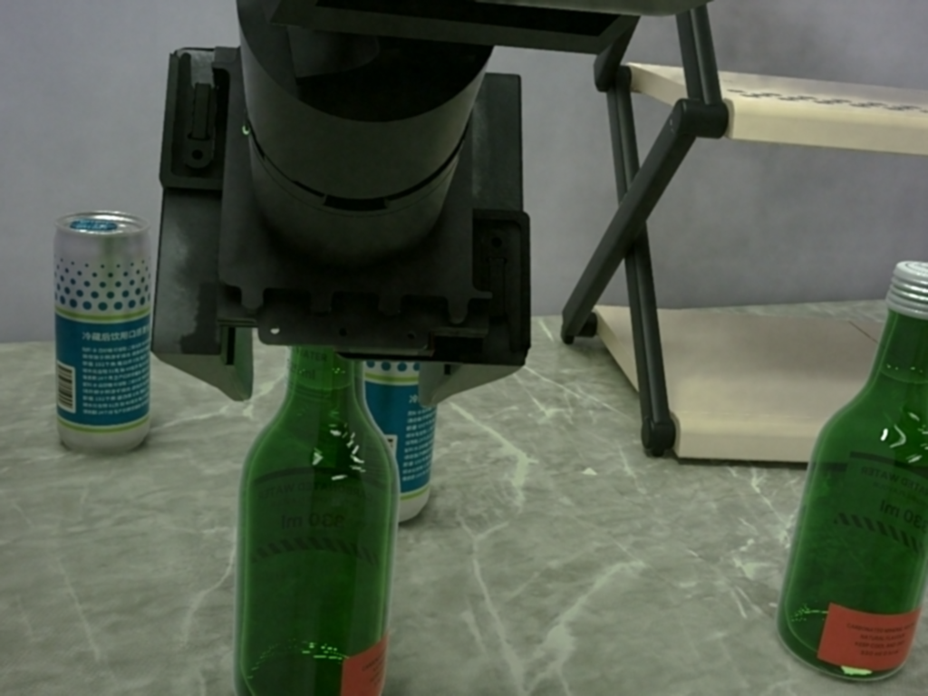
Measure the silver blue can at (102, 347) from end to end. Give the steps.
Physical size ≈ 14.1 cm
Opposite edges: (102, 211), (102, 454)
Apparent size = 454 − 211 = 243 px
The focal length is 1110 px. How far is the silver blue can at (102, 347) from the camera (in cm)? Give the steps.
Depth = focal length × physical size ÷ apparent size = 1110 × 14.1 ÷ 243 = 64.4 cm
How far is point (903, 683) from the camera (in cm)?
51.3
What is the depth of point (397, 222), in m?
0.29
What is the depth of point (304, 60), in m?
0.22
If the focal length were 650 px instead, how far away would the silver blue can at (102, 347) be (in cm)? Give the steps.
Depth = focal length × physical size ÷ apparent size = 650 × 14.1 ÷ 243 = 37.7 cm
